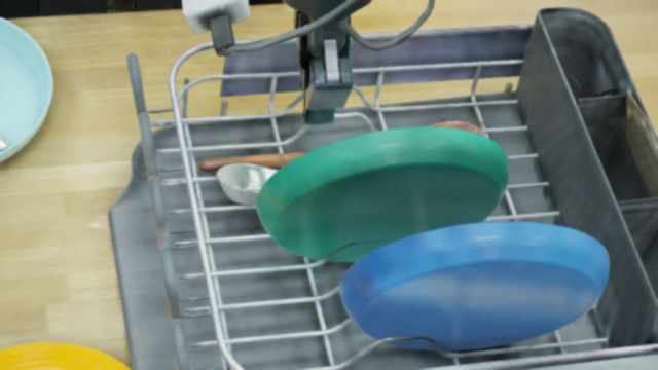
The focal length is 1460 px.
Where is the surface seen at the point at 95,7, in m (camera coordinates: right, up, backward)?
(-0.345, 0.262, -2.155)

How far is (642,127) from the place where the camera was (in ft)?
3.583

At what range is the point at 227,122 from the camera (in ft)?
3.940

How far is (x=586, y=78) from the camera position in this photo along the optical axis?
1.200 meters

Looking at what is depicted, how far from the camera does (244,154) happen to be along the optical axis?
119.2 cm

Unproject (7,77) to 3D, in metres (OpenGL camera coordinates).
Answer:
(-0.273, 0.091, -1.242)

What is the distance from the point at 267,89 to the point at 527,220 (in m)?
0.236

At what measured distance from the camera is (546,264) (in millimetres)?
927

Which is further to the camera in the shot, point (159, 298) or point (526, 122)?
point (526, 122)

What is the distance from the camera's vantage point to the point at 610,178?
1.161 meters

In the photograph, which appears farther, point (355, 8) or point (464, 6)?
point (464, 6)

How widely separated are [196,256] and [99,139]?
159 millimetres

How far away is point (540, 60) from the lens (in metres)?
1.167

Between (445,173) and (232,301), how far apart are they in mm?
210

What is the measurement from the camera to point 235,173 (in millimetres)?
1136

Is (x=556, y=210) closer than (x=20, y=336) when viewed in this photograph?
No

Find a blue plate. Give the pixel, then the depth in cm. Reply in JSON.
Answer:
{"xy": [502, 276], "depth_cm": 93.9}

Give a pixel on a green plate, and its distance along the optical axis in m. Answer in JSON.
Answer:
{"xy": [345, 197], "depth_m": 1.002}

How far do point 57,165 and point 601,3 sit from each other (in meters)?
0.555
